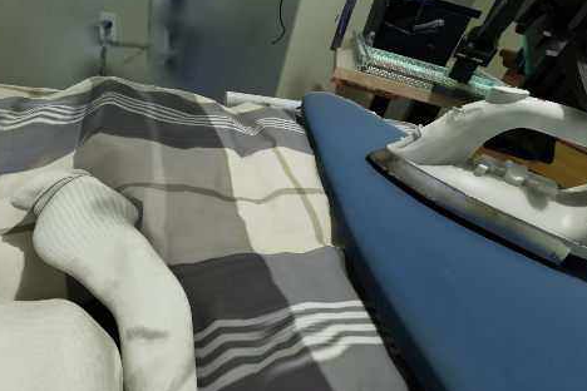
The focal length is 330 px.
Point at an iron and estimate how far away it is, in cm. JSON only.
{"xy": [511, 213], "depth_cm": 30.8}
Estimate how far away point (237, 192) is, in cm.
34.3
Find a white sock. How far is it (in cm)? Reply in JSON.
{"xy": [68, 229], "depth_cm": 21.2}
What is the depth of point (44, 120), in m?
0.352
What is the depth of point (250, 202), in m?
0.334
